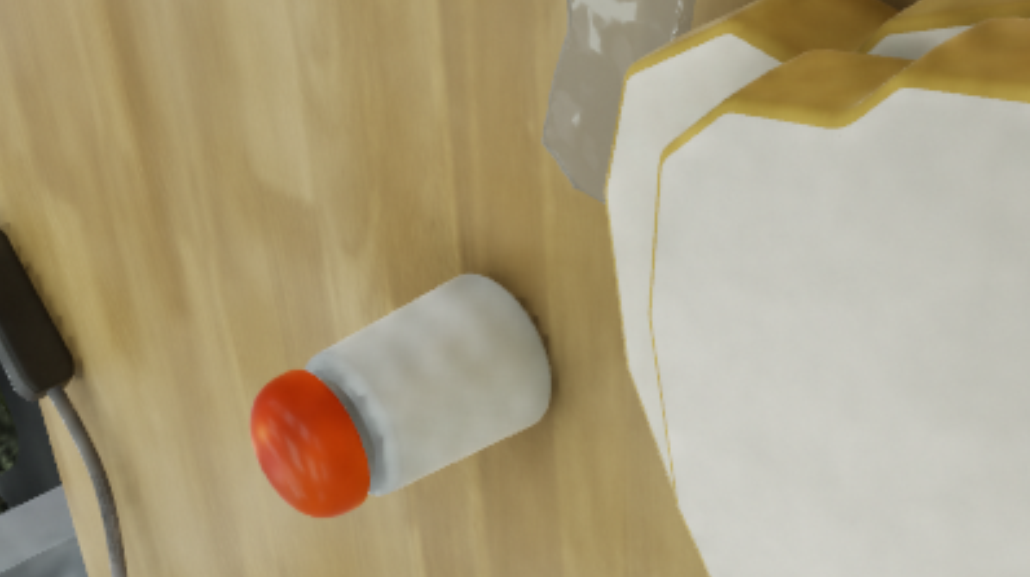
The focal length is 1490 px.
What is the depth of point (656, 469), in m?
0.283
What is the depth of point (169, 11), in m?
0.366
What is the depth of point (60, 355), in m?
0.534
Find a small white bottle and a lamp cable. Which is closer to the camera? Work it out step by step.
Small white bottle: pixel (405, 386), depth ≈ 28.1 cm
Lamp cable: pixel (84, 446), depth ≈ 53.9 cm
Depths: 28.1 < 53.9
Answer: small white bottle
